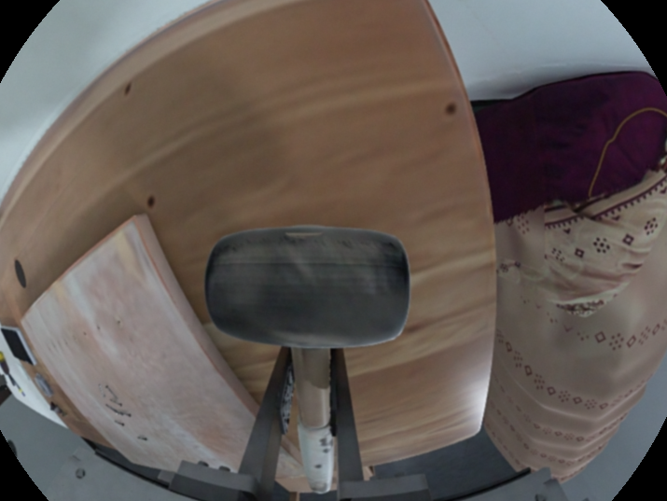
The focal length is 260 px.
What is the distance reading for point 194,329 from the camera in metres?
0.166

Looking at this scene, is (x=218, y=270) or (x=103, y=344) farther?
(x=103, y=344)

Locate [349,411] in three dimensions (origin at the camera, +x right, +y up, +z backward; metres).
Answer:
(0.007, -0.066, -0.090)

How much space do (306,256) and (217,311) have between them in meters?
0.042

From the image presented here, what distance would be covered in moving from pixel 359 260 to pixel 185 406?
235 mm

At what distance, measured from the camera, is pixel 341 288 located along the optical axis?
8.8 centimetres

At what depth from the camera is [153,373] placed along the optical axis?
17.7 centimetres

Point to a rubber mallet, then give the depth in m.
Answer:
(368, 296), 0.088 m

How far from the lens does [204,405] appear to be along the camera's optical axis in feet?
0.613

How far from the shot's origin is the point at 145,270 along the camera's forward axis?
0.490 feet

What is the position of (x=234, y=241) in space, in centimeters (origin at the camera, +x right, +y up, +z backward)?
(-4.0, 0.4, -9.8)

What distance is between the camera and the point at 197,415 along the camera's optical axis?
0.631ft

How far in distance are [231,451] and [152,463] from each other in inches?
8.98

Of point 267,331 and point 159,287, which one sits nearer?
point 267,331

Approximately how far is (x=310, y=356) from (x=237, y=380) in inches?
4.77

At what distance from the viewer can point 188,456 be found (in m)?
0.222

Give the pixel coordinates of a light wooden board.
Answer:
(134, 336)

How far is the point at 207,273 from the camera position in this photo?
0.092 m

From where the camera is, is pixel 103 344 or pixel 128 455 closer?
pixel 103 344
